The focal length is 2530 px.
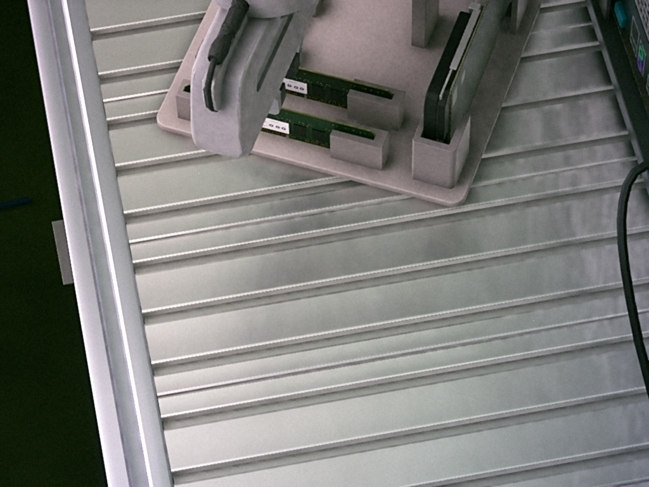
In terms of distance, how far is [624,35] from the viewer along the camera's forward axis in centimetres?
172.2

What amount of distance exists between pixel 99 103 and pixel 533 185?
0.301m

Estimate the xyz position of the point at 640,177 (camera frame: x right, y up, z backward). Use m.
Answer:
(0.210, 0.044, -1.683)

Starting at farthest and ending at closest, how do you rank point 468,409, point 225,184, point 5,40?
point 5,40 > point 225,184 > point 468,409

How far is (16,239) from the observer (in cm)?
257.5

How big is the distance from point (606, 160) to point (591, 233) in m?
0.061

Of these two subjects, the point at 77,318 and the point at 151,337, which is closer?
the point at 151,337

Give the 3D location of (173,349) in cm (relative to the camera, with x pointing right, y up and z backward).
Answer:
(-9.6, -6.7, -161.2)

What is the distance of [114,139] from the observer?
1.708 metres

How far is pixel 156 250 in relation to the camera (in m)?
1.656

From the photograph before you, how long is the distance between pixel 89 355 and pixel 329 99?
24.9 centimetres

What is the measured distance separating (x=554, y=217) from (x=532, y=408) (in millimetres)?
147

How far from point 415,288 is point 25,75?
1.146 meters

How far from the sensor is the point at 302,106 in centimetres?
171.4

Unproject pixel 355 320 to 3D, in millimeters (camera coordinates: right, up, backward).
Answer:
(20, -49, -1622)

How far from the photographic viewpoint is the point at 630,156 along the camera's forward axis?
169.2cm

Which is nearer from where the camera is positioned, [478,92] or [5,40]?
[478,92]

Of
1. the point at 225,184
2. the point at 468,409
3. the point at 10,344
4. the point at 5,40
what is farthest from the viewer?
the point at 5,40

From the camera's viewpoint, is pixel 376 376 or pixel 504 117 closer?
pixel 376 376

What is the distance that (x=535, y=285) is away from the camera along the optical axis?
1.635m

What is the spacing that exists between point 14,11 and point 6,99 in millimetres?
121

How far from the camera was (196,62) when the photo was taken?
1.525 meters

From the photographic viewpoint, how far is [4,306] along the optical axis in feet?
8.297
